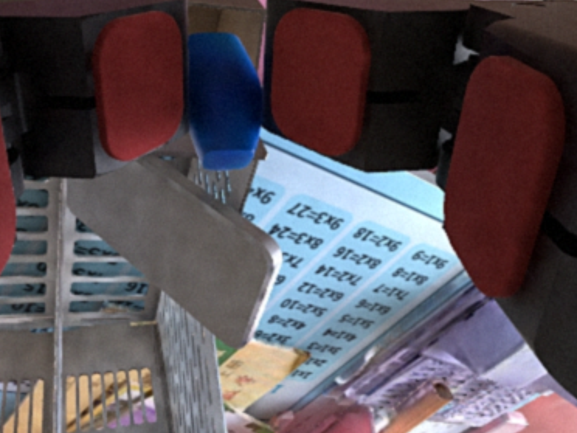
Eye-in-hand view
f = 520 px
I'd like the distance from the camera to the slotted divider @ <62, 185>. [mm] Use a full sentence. Along the camera's viewing axis, the slotted divider @ <62, 185> is 202 mm out.
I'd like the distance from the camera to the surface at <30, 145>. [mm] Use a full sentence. Along the camera's viewing axis, the surface at <30, 145> is 111 mm out.
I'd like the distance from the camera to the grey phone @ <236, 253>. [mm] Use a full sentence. Along the camera's viewing axis, the grey phone @ <236, 253> is 245 mm out.
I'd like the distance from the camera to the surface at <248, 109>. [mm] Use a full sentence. Along the camera's viewing axis, the surface at <248, 109> is 153 mm out.
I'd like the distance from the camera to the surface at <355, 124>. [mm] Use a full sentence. Along the camera's viewing axis, the surface at <355, 124> is 123 mm out.
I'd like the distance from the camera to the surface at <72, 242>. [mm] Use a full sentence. Along the camera's viewing axis, the surface at <72, 242> is 354 mm out.
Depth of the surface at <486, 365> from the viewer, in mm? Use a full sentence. The depth of the surface at <486, 365> is 567 mm.
